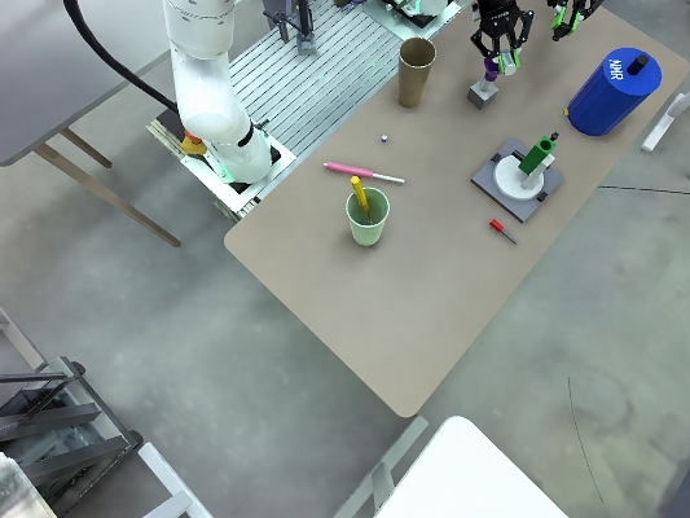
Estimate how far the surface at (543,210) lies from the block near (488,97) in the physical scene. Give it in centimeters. 33
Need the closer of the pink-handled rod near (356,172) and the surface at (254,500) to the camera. pink-handled rod near (356,172)
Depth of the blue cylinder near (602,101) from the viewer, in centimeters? 88
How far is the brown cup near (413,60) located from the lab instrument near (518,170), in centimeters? 39
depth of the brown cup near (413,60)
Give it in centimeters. 95
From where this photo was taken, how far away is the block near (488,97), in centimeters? 98
